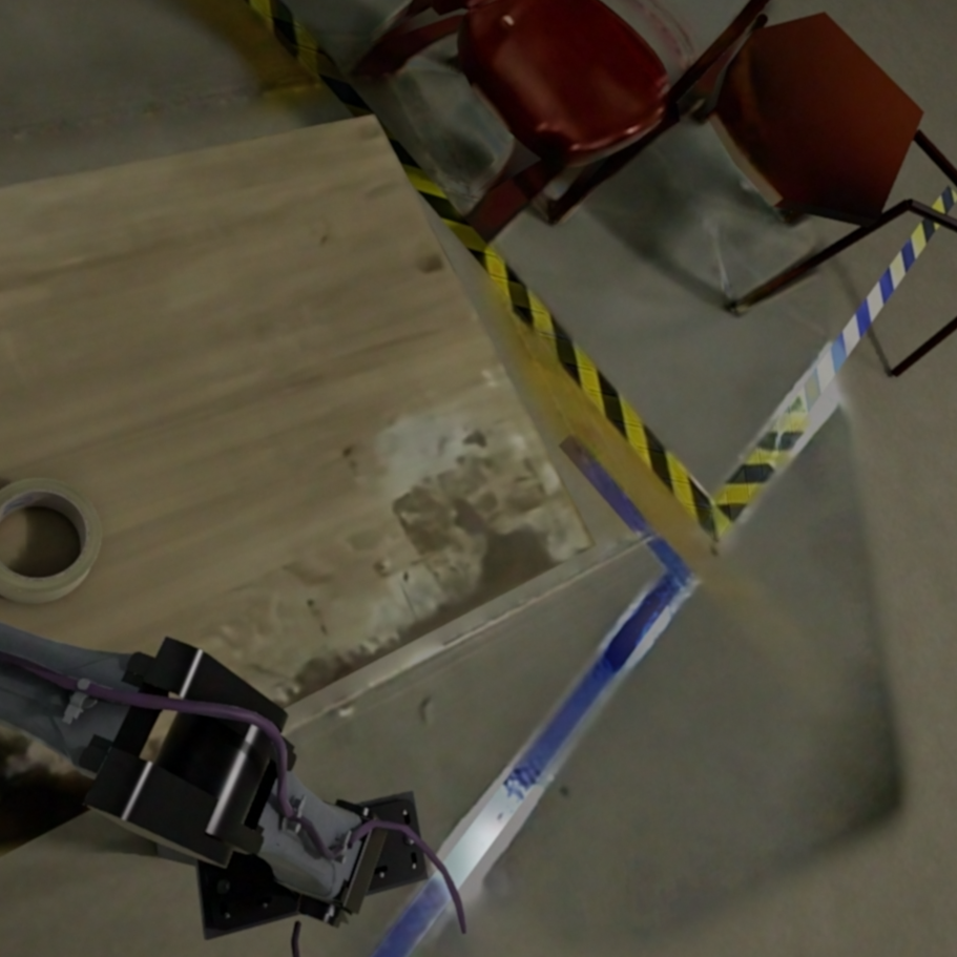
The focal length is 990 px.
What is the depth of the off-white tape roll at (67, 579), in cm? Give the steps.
Physical span ≈ 10.8 cm
Edges: (37, 478), (37, 602)
Apparent span = 602 − 478 = 124 px
Distance from the camera = focal length × physical span ÷ apparent span = 990 × 10.8 ÷ 124 = 86.2 cm
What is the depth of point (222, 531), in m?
0.971
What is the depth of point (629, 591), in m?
2.041
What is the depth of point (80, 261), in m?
1.002
